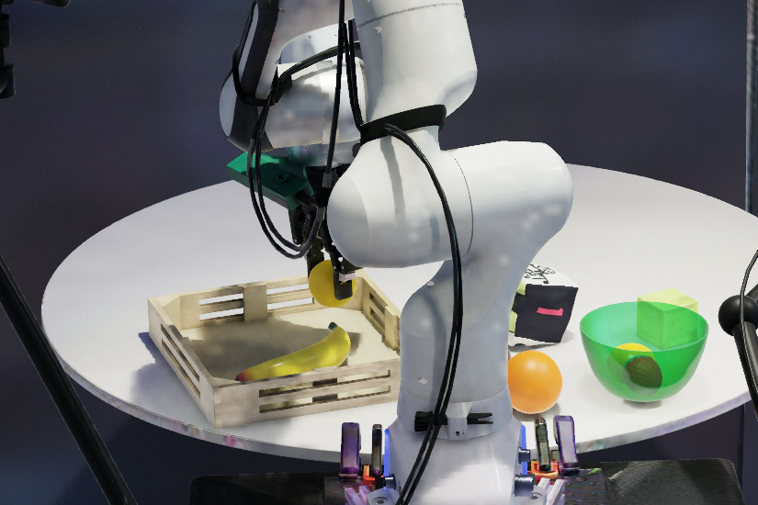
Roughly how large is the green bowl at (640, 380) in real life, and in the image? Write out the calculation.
Real size ≈ 13.7 cm
Edge pixels: (585, 351), (703, 351)
Size in the image = 703 − 585 = 118 px
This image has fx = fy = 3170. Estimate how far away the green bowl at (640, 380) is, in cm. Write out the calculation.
Depth = focal length × real size ÷ size in the image = 3170 × 13.7 ÷ 118 = 368.0 cm
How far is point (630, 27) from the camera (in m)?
4.634
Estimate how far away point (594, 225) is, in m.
4.280
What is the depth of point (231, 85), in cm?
362.1
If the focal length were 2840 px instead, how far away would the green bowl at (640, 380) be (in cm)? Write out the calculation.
Depth = focal length × real size ÷ size in the image = 2840 × 13.7 ÷ 118 = 329.7 cm
